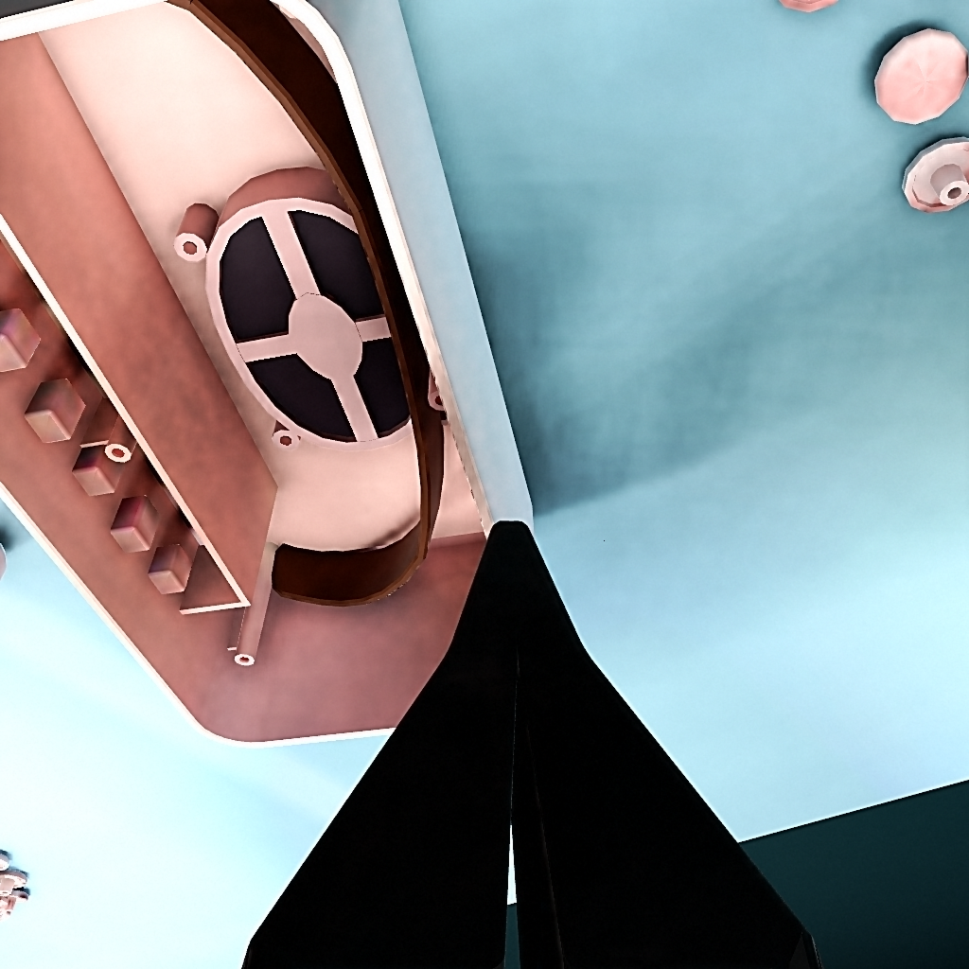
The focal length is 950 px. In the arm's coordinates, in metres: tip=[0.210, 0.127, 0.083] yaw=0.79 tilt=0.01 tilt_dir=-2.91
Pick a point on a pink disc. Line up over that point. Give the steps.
Pink disc: at (947, 175)
Spot straight below the gripper: (504, 239)
Offset right in the image: about 0.086 m
Offset up in the image: about 0.019 m
Image right, in the arm's axes = (cos(yaw), sin(yaw)) = (cos(0.79), sin(0.79)) = (0.704, 0.710)
Image up, in the arm's axes = (-sin(yaw), cos(yaw)) = (-0.710, 0.704)
Move = offset right * image right + offset up * image up = 0.086 * (0.704, 0.710) + 0.019 * (-0.710, 0.704) = (0.047, 0.074) m
Target = tip + move = (0.210, 0.127) + (0.047, 0.074) = (0.257, 0.201) m
Distance to move = sqrt(0.047^2 + 0.074^2) = 0.088 m
Lined up before moving (within 0.02 m)? 0.088 >= 0.02, so no
